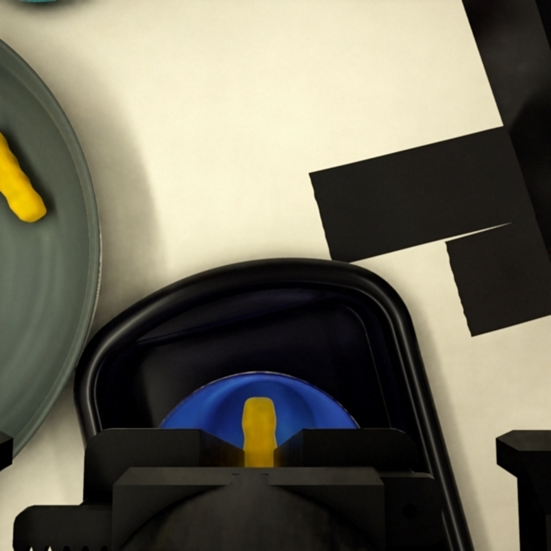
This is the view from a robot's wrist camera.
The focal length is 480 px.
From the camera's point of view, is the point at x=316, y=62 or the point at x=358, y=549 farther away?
The point at x=316, y=62.
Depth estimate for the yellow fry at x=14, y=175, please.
9.1 in.
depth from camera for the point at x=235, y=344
9.4 in.
